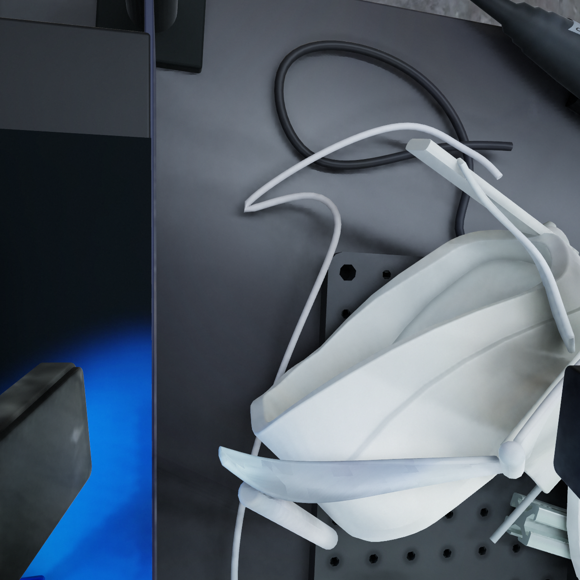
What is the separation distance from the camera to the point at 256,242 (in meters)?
0.33

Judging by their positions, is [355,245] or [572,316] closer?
[572,316]

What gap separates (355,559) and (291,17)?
0.34 meters

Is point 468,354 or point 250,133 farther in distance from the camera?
point 250,133

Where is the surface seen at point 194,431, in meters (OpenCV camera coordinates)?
(-0.057, 0.085, 0.325)

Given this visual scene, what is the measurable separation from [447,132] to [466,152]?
38mm

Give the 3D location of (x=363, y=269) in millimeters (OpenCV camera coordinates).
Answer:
(45, -12, 334)

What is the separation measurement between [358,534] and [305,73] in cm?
26.4

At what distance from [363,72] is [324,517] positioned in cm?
27.9

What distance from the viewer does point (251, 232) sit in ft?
1.09

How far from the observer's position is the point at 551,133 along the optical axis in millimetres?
378

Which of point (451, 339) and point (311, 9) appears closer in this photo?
point (451, 339)

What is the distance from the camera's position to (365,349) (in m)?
0.32

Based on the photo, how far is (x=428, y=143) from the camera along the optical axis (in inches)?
9.56

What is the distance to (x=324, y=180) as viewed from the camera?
34.1 cm

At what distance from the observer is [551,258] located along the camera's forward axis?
0.870ft

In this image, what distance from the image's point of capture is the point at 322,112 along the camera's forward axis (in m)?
0.34

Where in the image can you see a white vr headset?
(480, 360)
